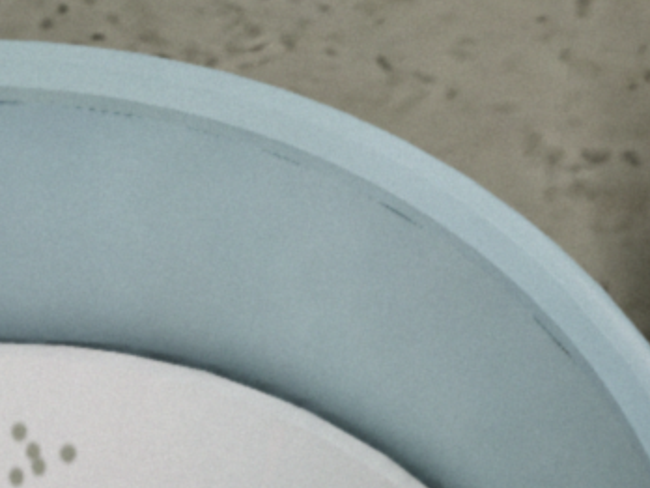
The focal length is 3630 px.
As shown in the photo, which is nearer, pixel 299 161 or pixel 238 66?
pixel 299 161

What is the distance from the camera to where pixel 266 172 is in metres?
0.479

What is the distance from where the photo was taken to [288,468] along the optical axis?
1.611 feet

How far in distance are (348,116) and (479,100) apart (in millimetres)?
139

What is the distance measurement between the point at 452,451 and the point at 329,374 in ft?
0.073

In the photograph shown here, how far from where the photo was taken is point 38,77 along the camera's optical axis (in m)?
0.485

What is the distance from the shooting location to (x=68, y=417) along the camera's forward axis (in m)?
0.502

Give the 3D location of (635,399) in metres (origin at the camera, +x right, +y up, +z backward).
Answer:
(0.037, -0.019, -0.438)

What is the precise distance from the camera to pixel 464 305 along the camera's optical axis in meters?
0.467

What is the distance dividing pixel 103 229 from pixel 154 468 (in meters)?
0.034

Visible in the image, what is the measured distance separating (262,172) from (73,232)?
3.4cm

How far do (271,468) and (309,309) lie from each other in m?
0.023

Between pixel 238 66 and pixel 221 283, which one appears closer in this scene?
pixel 221 283

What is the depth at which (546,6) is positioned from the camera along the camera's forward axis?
0.623 meters

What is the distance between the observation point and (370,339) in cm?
48.4

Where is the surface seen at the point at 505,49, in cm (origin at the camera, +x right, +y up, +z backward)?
(3.1, 3.3, -61.7)

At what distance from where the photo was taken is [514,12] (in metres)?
0.623

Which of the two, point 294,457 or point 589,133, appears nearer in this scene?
point 294,457

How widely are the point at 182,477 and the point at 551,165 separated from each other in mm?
123

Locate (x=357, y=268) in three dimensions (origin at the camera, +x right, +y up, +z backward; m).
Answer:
(0.004, -0.003, -0.479)

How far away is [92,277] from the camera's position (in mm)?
502
